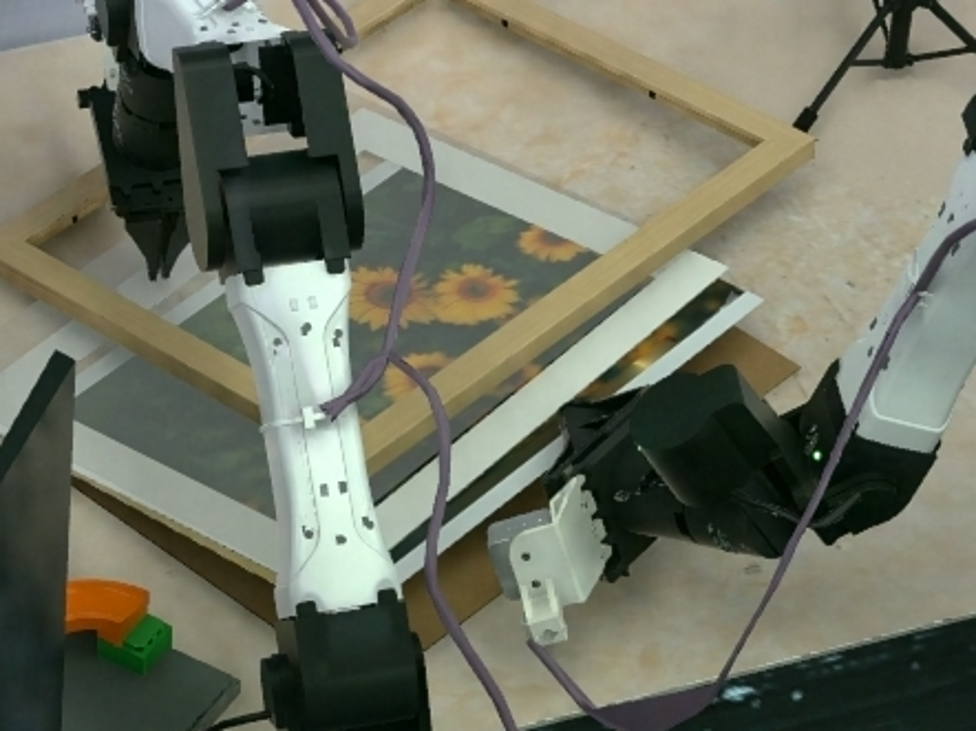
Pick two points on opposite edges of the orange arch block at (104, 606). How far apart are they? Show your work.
Physical size: about 3.4 cm
Opposite edges: (97, 635), (111, 581)
Size in the image = sqrt((111 - 97)^2 + (635 - 581)^2) = 56 px
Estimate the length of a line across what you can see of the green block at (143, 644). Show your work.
Physical size: about 4.1 cm
Opposite edges: (110, 661), (172, 631)
Size in the image = sqrt((172 - 110)^2 + (661 - 631)^2) = 69 px
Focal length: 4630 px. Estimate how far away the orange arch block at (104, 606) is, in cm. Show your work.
Depth = focal length * physical size / size in the image = 4630 * 3.4 / 56 = 281.1 cm
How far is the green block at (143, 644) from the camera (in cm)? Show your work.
Depth = focal length * physical size / size in the image = 4630 * 4.1 / 69 = 275.1 cm
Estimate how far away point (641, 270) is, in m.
2.971
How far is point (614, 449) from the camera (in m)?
2.752
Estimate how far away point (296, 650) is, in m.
2.555
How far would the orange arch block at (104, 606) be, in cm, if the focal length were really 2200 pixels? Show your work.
Depth = focal length * physical size / size in the image = 2200 * 3.4 / 56 = 133.6 cm
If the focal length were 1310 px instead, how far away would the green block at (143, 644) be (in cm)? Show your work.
Depth = focal length * physical size / size in the image = 1310 * 4.1 / 69 = 77.8 cm
